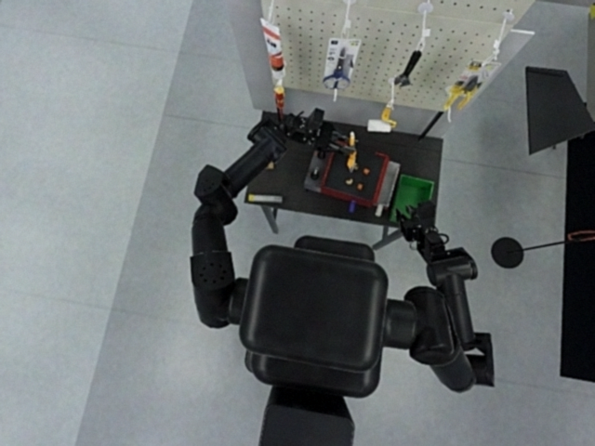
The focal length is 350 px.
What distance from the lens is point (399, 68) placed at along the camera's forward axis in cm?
102.8

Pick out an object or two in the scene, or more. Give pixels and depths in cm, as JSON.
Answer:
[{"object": "paint roller", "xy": [373, 124], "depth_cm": 122.5}, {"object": "red metal box", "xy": [314, 181], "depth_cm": 132.5}, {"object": "yellow pliers", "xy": [476, 74], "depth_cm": 88.5}, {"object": "blue scissors", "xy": [337, 66], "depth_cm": 92.9}]

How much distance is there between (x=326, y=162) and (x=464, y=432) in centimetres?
180.6

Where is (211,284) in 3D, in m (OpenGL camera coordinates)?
(-0.166, -0.120, -0.687)

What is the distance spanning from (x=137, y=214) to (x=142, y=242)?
19.5 cm

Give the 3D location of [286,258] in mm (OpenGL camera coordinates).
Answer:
(-17, -58, -578)

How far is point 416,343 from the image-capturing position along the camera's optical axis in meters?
0.69

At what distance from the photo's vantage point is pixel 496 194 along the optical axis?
2.30 metres

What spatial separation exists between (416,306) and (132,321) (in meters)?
1.95

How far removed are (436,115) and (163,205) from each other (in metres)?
1.74

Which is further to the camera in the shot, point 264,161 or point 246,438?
point 246,438

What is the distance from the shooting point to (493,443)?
2024 mm

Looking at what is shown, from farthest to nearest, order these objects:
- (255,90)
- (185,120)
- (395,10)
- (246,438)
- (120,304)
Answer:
(185,120) > (120,304) > (246,438) > (255,90) > (395,10)

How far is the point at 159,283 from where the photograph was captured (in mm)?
2211

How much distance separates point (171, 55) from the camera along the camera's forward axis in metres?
2.51

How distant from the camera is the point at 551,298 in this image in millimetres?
2174

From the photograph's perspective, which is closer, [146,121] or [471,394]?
[471,394]

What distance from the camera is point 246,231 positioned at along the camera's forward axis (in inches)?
89.31
